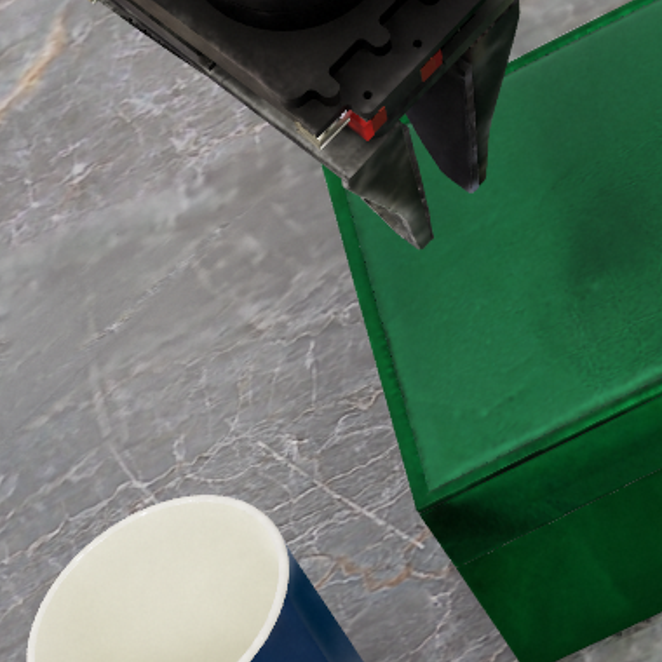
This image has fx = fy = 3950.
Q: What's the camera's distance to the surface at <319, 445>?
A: About 133.3 cm.
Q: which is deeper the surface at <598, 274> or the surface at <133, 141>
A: The surface at <133, 141> is the farther one.
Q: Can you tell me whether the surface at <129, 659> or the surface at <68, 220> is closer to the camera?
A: The nearer one is the surface at <129, 659>.
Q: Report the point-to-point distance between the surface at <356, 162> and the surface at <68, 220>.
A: It's about 43.4 cm.
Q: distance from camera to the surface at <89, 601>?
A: Close to 117.9 cm.
